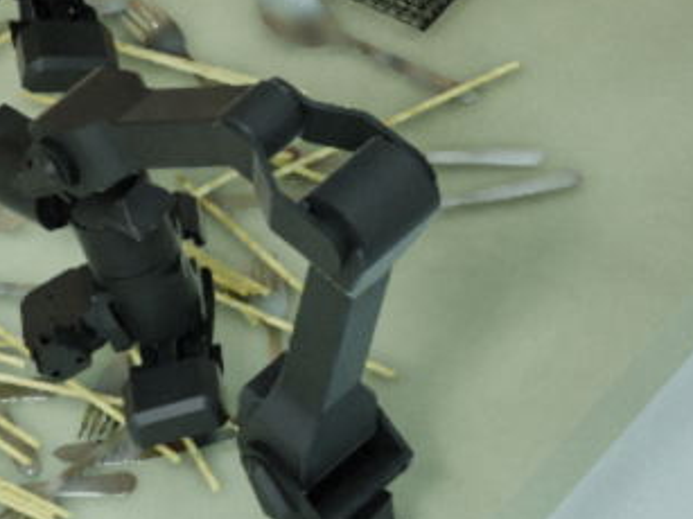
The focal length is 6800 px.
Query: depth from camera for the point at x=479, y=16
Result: I'd estimate 4.56 m.
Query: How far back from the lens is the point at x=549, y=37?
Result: It's about 4.54 m away.
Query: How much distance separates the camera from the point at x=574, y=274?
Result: Roughly 4.39 m from the viewpoint.
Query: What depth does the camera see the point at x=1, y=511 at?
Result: The point at x=1, y=511 sits about 4.30 m away.
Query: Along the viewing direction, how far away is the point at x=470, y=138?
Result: It's 4.48 m away.
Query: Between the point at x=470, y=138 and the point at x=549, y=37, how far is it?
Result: Looks like 0.10 m.
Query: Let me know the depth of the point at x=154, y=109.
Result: It's roughly 4.04 m from the lens.
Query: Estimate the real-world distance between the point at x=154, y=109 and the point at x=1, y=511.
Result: roughly 0.37 m
